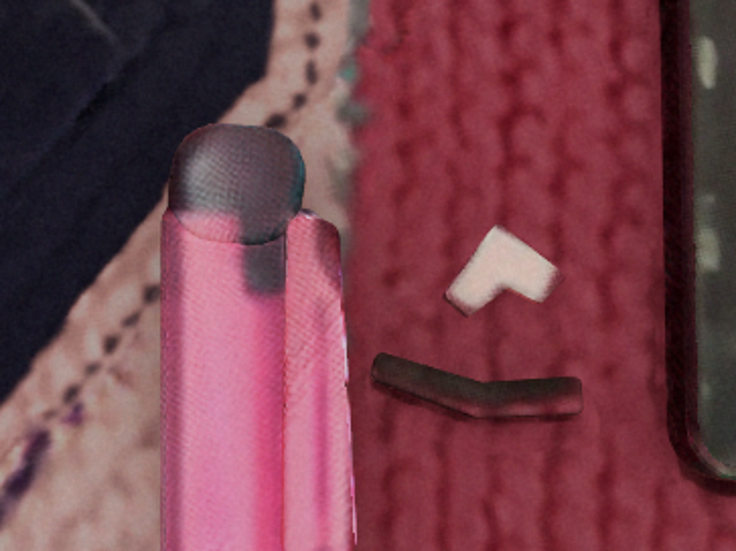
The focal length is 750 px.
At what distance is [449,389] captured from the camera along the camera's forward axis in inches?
3.96

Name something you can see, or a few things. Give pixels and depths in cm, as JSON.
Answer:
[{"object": "pink utility knife", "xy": [222, 468], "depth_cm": 7.0}, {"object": "small white scrap", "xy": [538, 276], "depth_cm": 10.7}]

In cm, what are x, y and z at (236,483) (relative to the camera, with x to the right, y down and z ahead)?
(-1.3, 2.0, 7.0)

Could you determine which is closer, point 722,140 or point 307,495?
point 307,495

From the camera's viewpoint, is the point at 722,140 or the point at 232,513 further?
the point at 722,140

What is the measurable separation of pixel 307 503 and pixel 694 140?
0.076 meters

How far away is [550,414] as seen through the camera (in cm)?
10.3

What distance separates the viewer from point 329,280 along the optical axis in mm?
74

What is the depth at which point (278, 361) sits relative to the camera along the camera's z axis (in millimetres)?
74

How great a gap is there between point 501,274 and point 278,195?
4.0 cm

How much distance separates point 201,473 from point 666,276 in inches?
2.81

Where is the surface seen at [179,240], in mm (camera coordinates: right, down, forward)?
(-19, -4, 74)

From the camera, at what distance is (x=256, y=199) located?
7.6 cm

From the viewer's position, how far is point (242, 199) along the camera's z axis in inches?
2.98

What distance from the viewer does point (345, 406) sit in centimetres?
7.2

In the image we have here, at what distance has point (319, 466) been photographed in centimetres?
7.0

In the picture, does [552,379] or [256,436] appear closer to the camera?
[256,436]
